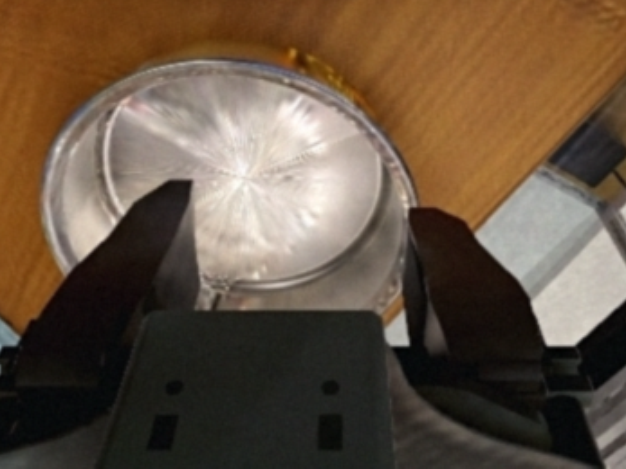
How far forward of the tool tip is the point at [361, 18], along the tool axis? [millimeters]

Still 51 mm.

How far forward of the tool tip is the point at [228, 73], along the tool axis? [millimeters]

Still 20 mm.

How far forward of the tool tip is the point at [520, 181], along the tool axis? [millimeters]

Still 51 mm.

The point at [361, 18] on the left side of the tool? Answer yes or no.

No

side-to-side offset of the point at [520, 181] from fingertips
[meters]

I'd say 0.064 m right.

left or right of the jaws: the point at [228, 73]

Confirmed: left.

